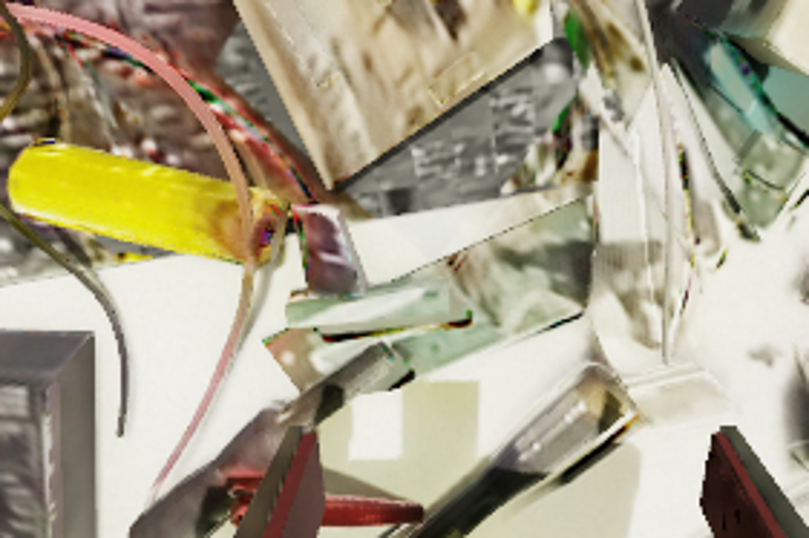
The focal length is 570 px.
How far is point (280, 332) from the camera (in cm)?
18.9
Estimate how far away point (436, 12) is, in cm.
14.8
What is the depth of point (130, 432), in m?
0.204
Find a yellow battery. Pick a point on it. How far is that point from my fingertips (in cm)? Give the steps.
Where the fingertips would meet: at (512, 471), depth ~ 12.6 cm
Yellow battery: at (67, 188), depth ~ 14.5 cm
Forward = object depth - fingertip depth = 14.5 - 12.6 = 1.9 cm
Right of the fingertips ~ -11.2 cm
Down from the fingertips ~ -6.3 cm
Total distance = sqrt(forward**2 + right**2 + down**2) = sqrt(1.9**2 + (-11.2)**2 + (-6.3)**2) = 13.0 cm
